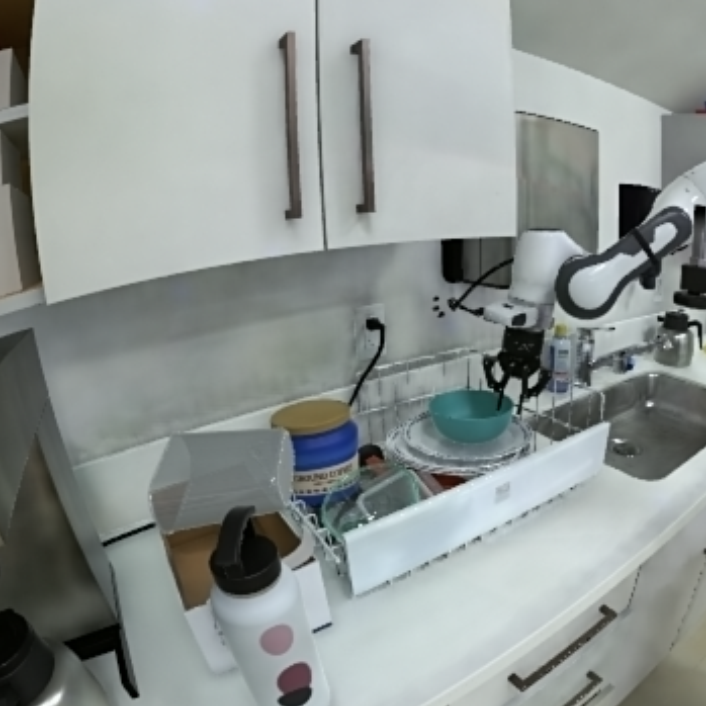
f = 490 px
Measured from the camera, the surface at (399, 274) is 1063 millimetres away.
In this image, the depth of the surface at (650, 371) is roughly 1470 millimetres.
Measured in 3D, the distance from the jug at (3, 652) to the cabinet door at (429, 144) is 812 millimetres.
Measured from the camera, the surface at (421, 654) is 525 millimetres away.
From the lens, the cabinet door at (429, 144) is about 659 millimetres away.
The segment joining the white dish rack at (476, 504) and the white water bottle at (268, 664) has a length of 399 millimetres.
